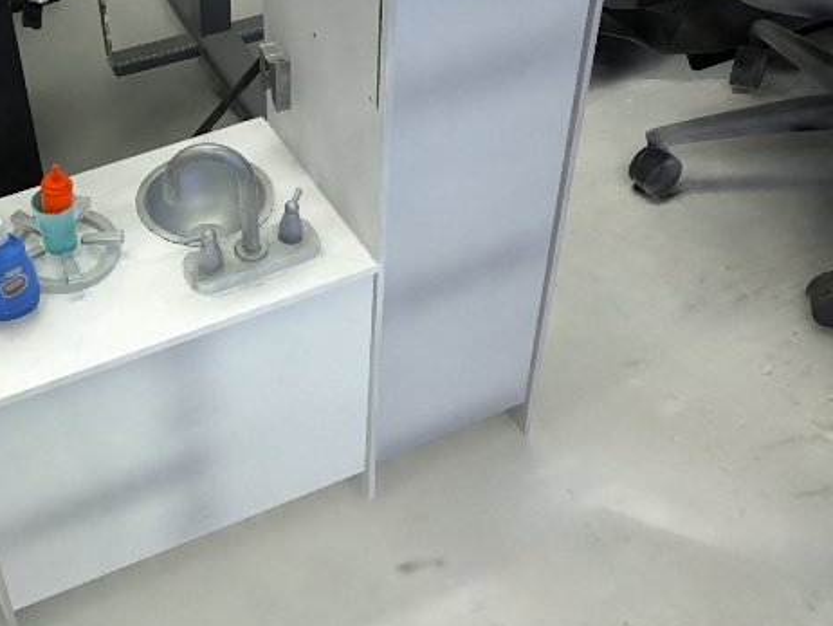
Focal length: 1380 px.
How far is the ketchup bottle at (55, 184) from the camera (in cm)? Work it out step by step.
Actual size ~ 5.2 cm
Edges: (53, 166), (59, 212)
Apparent size = sqrt((59 - 53)**2 + (212 - 166)**2) = 46 px
Depth = focal length * actual size / apparent size = 1380 * 5.2 / 46 = 156.0 cm
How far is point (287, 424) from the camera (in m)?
1.69
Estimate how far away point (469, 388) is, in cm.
181.9
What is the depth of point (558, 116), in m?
1.54
